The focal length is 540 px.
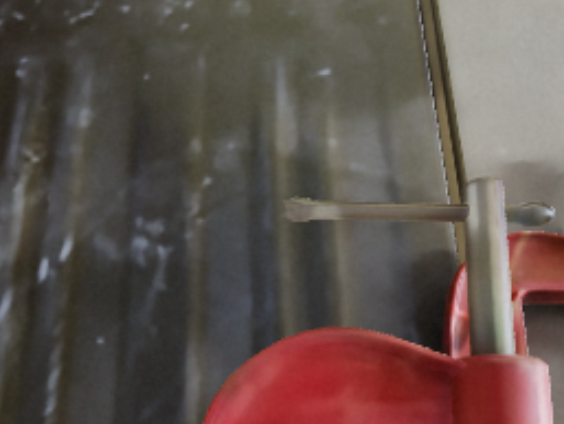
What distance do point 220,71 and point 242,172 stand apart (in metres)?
0.051

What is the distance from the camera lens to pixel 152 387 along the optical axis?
0.176 m

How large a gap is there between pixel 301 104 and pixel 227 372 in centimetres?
11.7

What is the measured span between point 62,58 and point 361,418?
0.211 metres

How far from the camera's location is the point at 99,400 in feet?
0.571

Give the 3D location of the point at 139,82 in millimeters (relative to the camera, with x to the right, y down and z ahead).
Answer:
(-62, -52, 243)

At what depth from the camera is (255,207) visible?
21.4cm

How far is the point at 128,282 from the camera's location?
0.197 meters

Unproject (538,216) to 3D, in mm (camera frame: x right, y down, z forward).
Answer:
(54, 2, 122)

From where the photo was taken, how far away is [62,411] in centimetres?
17.1

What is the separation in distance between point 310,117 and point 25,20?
0.446 feet

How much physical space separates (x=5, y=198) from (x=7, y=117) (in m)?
0.039

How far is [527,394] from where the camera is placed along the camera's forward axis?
9.8 cm

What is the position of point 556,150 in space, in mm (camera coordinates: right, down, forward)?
(107, -21, 233)

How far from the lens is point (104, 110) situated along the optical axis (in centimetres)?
23.5

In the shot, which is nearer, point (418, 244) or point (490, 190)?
point (490, 190)

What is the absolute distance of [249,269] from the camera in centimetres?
20.1

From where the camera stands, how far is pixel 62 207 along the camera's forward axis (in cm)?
21.0

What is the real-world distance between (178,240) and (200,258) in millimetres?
11

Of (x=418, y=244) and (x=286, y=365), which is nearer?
(x=286, y=365)
